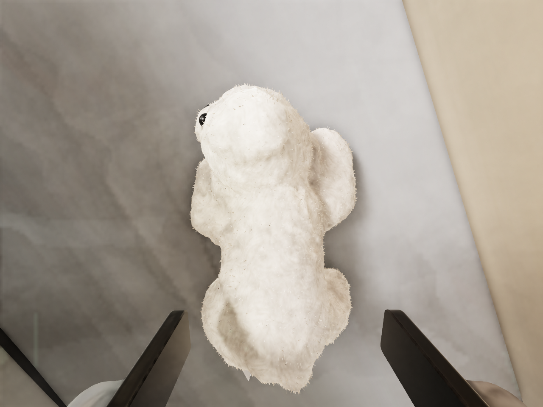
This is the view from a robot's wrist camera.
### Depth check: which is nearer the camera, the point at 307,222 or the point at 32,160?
the point at 307,222

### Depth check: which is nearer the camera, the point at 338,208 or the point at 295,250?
the point at 295,250

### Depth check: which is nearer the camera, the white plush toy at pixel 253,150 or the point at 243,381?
the white plush toy at pixel 253,150

